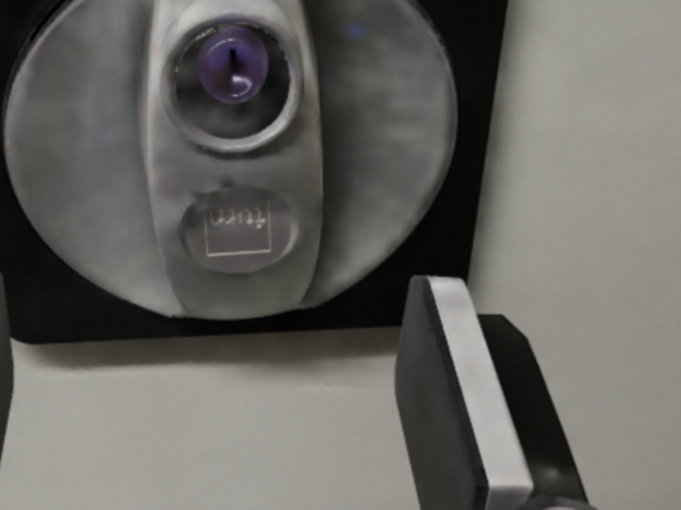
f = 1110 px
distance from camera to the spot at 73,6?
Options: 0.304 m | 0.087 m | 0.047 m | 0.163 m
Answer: 0.163 m
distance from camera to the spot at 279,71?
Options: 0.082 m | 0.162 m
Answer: 0.162 m
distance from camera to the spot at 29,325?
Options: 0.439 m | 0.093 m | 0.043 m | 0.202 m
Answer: 0.202 m
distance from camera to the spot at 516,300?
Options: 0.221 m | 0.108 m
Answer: 0.221 m
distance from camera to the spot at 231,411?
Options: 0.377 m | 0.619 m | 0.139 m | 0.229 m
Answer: 0.229 m
